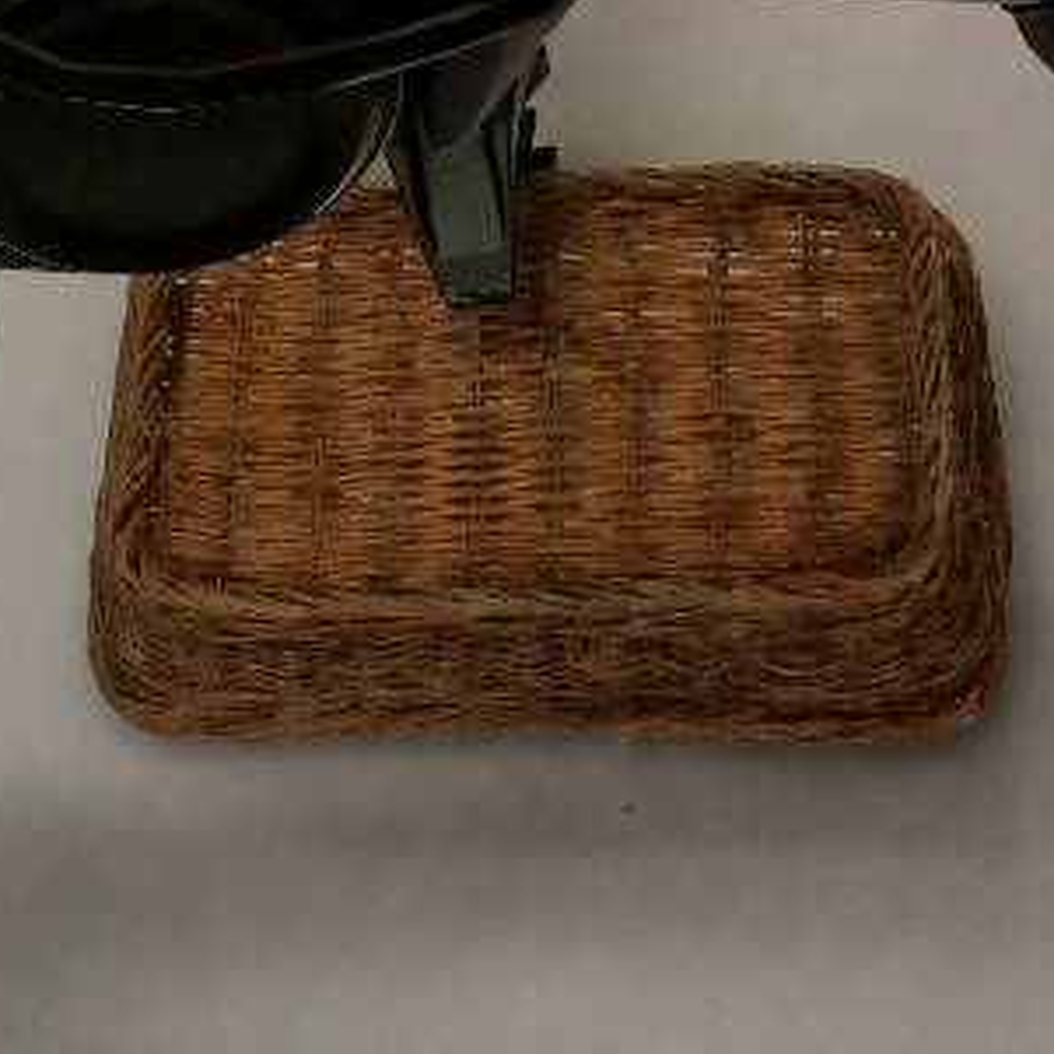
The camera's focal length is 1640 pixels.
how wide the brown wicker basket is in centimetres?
17.6 cm

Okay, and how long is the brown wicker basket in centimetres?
28.1 cm

